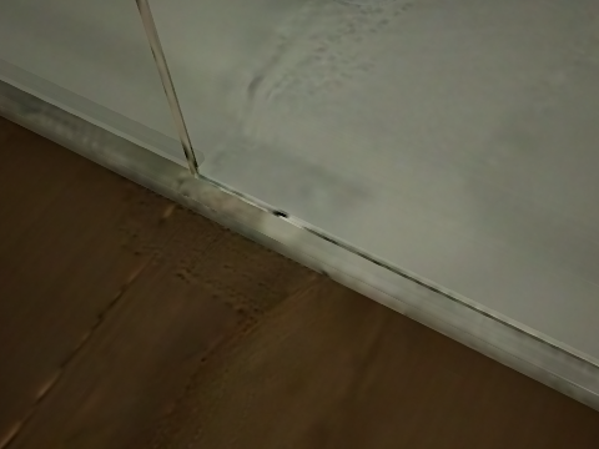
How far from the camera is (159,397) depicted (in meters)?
0.554

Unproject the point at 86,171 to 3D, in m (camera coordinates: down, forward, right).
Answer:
(-0.053, 0.678, -0.214)

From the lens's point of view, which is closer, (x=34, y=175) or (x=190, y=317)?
(x=190, y=317)

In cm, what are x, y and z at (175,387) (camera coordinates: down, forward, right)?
(13.5, 55.7, -10.3)

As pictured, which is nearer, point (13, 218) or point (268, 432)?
point (268, 432)

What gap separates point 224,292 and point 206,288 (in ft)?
0.054

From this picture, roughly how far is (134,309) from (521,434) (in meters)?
0.339

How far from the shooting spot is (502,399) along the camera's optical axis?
538 mm

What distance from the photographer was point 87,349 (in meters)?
0.579

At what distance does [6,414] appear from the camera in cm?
55.3

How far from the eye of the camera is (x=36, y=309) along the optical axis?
23.66 inches

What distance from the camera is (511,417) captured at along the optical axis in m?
0.531

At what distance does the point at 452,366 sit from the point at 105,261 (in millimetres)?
324

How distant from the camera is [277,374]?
55.9 cm

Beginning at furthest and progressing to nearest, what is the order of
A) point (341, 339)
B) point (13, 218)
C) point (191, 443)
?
point (13, 218) > point (341, 339) > point (191, 443)

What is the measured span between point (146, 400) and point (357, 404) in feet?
0.566

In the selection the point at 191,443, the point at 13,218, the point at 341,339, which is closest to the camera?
the point at 191,443

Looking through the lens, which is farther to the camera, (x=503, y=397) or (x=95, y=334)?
(x=95, y=334)

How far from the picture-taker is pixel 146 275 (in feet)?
2.013

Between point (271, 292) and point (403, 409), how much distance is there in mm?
152

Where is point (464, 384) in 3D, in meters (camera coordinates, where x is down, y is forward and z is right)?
(0.130, 0.546, 0.134)

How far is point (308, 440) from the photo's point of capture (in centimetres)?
52.9

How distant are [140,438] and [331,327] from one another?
0.589 feet
